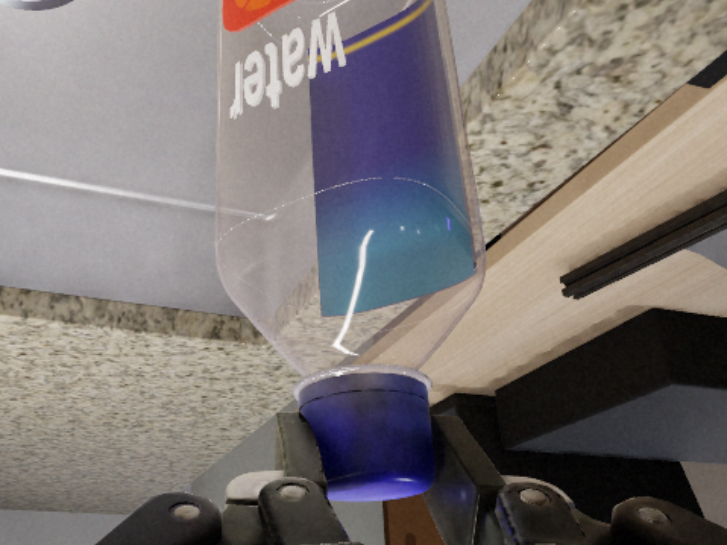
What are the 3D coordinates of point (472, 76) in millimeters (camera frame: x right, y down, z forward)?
(60, -112, 427)

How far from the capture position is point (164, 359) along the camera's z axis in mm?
737

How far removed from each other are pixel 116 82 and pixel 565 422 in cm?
64.1

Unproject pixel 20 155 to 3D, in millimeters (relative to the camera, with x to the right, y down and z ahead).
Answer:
(-347, -118, 677)

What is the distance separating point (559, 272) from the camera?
701 millimetres

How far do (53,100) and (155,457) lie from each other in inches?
29.16

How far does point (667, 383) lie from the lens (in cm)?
75.7

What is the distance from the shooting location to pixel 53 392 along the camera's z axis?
825mm

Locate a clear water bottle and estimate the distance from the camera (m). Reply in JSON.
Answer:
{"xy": [357, 252], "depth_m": 0.153}

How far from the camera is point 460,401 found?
1025 millimetres

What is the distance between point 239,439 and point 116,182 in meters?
0.501

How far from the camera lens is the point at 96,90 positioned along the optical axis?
1.999ft

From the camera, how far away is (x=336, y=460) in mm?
147

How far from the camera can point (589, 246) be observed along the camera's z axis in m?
0.659

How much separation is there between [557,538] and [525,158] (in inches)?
14.39
